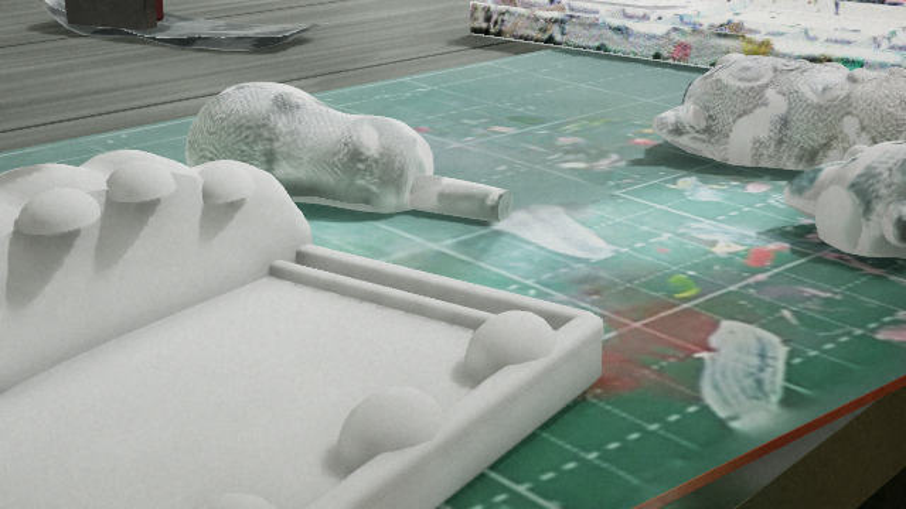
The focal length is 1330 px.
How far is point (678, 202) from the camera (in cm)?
40.9
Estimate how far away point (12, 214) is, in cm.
26.6
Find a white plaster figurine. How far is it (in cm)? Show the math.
Pixel: (371, 178)
Endpoints: (198, 113), (510, 213)
Apparent span = √((510 − 198)² + (213 − 113)²) = 328 px
Physical span ≈ 10.3 cm
Depth = focal length × physical span ÷ apparent span = 1330 × 10.3 ÷ 328 = 41.8 cm
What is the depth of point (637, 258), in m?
0.364
